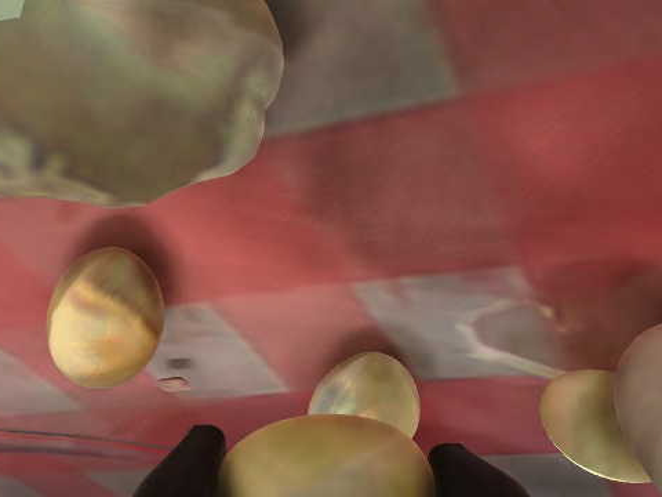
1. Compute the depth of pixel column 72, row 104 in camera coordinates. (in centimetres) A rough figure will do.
7 centimetres
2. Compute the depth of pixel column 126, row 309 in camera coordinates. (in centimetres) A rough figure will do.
13 centimetres
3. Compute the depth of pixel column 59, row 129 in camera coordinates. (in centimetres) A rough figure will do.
7 centimetres
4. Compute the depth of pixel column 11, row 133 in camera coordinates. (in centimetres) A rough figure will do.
7 centimetres
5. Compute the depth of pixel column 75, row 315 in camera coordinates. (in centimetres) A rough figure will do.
13 centimetres
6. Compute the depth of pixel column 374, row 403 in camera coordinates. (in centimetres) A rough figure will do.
14 centimetres
